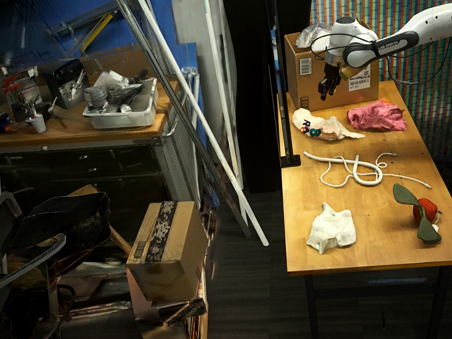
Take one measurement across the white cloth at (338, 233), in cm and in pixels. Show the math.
Physical size: about 15.5 cm
Endpoints: (311, 225), (356, 238)
Size in pixels = sqrt((356 - 311)^2 + (238 - 225)^2) = 47 px
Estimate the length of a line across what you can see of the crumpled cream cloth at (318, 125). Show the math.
Physical size: about 34.6 cm
Endpoints: (291, 119), (363, 137)
Size in pixels = sqrt((363 - 291)^2 + (137 - 119)^2) = 74 px
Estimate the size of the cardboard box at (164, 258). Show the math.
Physical size: about 41.8 cm
Endpoints: (157, 300), (176, 200)
Size in pixels = sqrt((176 - 157)^2 + (300 - 200)^2) = 102 px
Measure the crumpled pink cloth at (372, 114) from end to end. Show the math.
Physical size: about 23.6 cm
Endpoints: (346, 114), (402, 114)
Size in pixels = 402 - 346 = 56 px
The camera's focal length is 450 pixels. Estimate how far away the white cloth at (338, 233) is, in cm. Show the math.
Depth = focal length * physical size / size in pixels = 450 * 15.5 / 47 = 148.4 cm
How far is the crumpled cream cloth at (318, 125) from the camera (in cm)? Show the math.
Depth = focal length * physical size / size in pixels = 450 * 34.6 / 74 = 210.4 cm
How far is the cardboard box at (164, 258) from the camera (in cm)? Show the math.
Depth = focal length * physical size / size in pixels = 450 * 41.8 / 102 = 184.4 cm
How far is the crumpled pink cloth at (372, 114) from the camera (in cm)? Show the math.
Depth = focal length * physical size / size in pixels = 450 * 23.6 / 56 = 189.6 cm
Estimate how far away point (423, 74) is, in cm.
253.2
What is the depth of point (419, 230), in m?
1.443
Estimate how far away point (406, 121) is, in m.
2.010
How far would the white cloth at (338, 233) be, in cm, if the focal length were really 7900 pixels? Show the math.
Depth = focal length * physical size / size in pixels = 7900 * 15.5 / 47 = 2605.3 cm
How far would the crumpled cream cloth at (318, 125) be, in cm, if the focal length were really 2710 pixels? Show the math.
Depth = focal length * physical size / size in pixels = 2710 * 34.6 / 74 = 1267.1 cm
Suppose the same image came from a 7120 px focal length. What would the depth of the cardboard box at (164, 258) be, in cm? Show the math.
Depth = focal length * physical size / size in pixels = 7120 * 41.8 / 102 = 2917.8 cm
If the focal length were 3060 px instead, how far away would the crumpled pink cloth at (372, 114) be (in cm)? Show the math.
Depth = focal length * physical size / size in pixels = 3060 * 23.6 / 56 = 1289.6 cm
